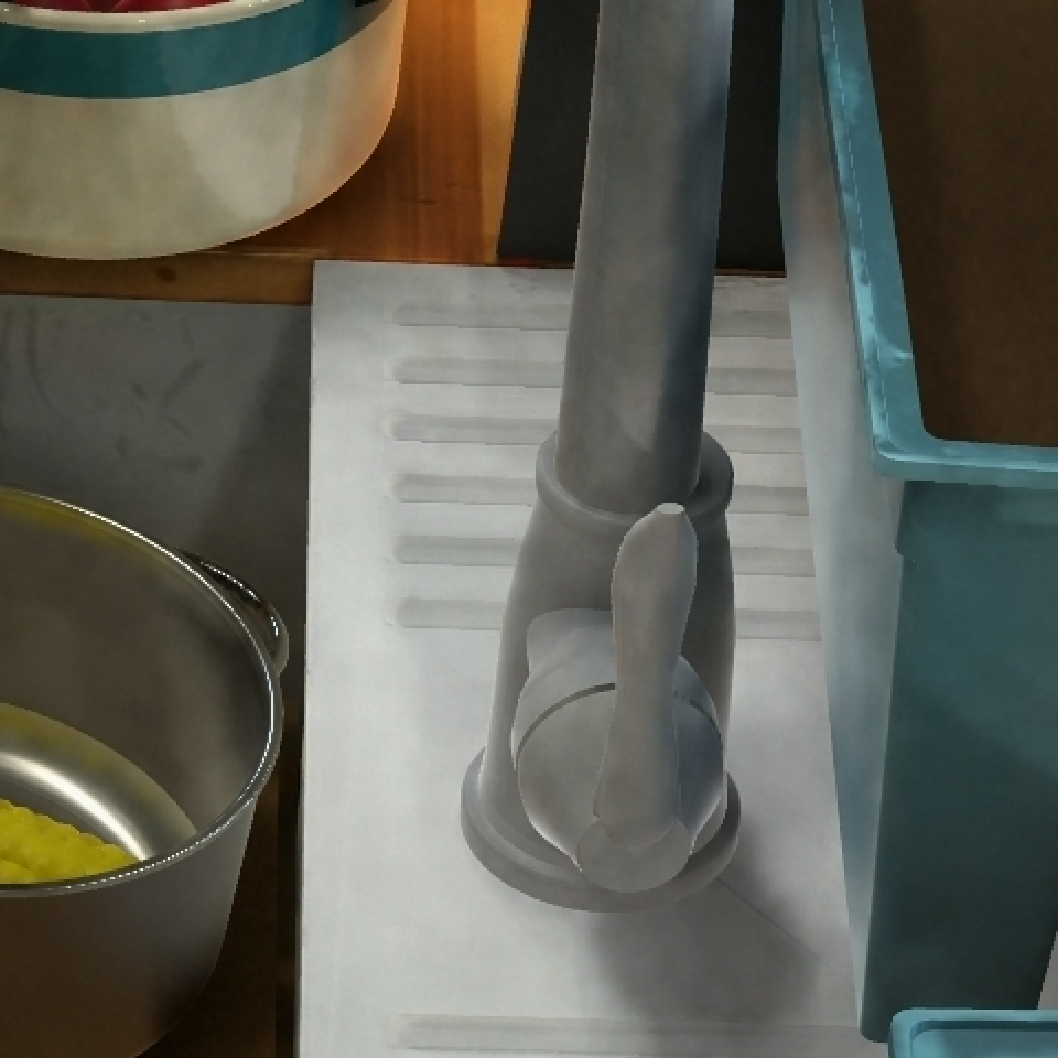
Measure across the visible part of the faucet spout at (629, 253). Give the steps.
Real span: about 2.2 cm
Endpoints: (577, 249), (716, 260)
Span in the image = sqrt((716 - 577)^2 + (260 - 249)^2) = 139 px
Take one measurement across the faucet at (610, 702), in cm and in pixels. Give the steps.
Real span: about 3.1 cm
Endpoints: (516, 714), (707, 690)
Span in the image = sqrt((707 - 516)^2 + (714 - 690)^2) = 193 px
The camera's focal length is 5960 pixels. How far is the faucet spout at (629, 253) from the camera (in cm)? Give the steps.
Distance = focal length * real span / span in the image = 5960 * 2.2 / 139 = 94.3 cm
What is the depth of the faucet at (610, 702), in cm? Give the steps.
Distance = focal length * real span / span in the image = 5960 * 3.1 / 193 = 95.7 cm
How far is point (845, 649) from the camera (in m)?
0.935
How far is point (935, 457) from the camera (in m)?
0.822
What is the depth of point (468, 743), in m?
1.032
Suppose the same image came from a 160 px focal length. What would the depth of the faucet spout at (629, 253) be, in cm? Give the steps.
Distance = focal length * real span / span in the image = 160 * 2.2 / 139 = 2.5 cm
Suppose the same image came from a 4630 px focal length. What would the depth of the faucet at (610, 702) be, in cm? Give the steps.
Distance = focal length * real span / span in the image = 4630 * 3.1 / 193 = 74.4 cm
